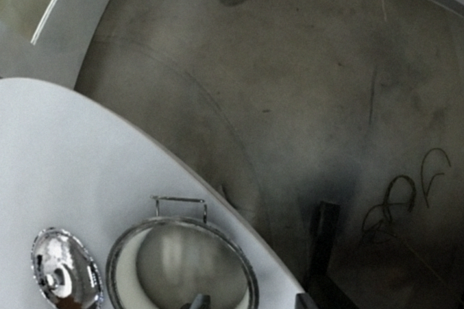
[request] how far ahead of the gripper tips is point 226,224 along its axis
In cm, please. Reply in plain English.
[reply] Depth-wise, along the approach, point 226,224 lies in front of the fingers by 4.5cm.
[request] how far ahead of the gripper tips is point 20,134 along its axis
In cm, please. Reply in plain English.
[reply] Depth-wise, along the approach, point 20,134 lies in front of the fingers by 4.4cm.
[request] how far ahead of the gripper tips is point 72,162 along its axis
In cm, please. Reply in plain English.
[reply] Depth-wise, along the approach, point 72,162 lies in front of the fingers by 4.5cm.
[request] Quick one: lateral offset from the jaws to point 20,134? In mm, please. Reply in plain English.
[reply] Taken left-right from the claw, point 20,134 is located 237mm left.
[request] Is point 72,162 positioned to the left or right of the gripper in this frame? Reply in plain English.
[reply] Relative to the gripper, point 72,162 is on the left.
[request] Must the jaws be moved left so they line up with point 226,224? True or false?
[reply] True.
